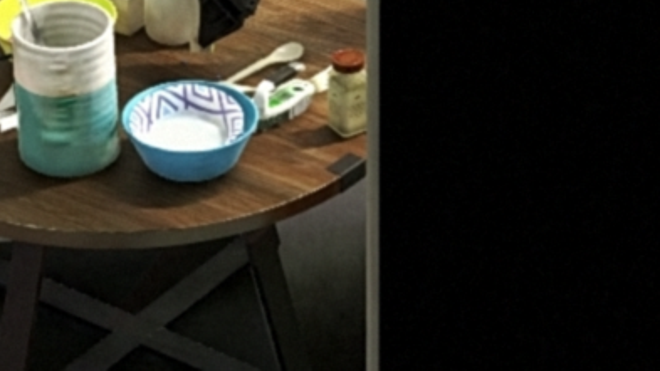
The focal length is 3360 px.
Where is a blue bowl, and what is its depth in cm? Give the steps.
Position in the image: (210, 158)
Opposite edges: (124, 130), (253, 130)
Apparent span = 253 - 124 = 129 px
Physical span ≈ 16.5 cm
Depth = focal length × physical span / apparent span = 3360 × 16.5 / 129 = 429.8 cm
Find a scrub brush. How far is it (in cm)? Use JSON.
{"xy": [298, 93], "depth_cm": 444.7}
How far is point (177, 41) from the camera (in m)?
4.607
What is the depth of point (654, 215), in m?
2.795
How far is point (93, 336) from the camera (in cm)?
473.8
